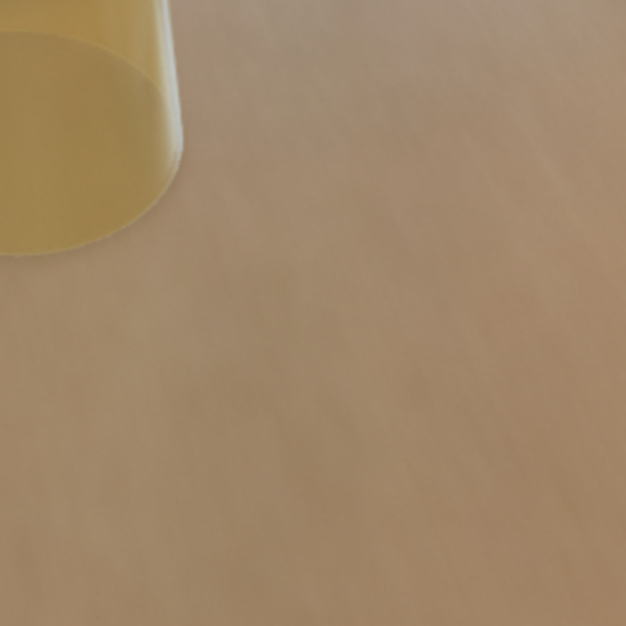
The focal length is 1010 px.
Camera distance of the point at [125, 398]?
1. 207 mm
2. 410 mm
Answer: 1
How far is the yellow plastic cup located at [57, 152] from where the picture was taken?
1. 368 mm
2. 202 mm
3. 670 mm
Answer: 2
What distance is there between the yellow plastic cup located at [57, 152] and the point at [586, 157]?
1. 145 mm
2. 78 mm
Answer: 1
I need to know if the point at [505, 430] is closer than 100 mm to the camera.
1. No
2. Yes
Answer: 1
If I'm looking through this camera, how far away is the point at [586, 157]?
1. 399 mm
2. 127 mm
3. 272 mm
4. 186 mm
Answer: 3
What is the depth value of the point at [455, 333]?
1. 231 mm
2. 119 mm
Answer: 1
